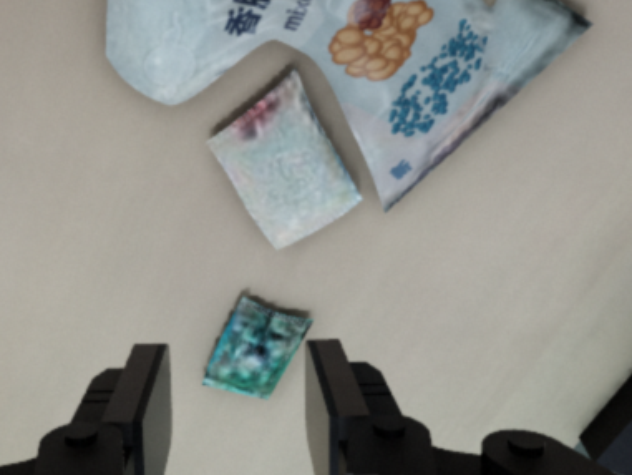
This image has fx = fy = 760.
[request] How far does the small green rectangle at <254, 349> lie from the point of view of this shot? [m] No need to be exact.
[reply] 0.36
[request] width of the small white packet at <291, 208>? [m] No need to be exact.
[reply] 0.05
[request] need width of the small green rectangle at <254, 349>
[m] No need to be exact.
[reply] 0.04
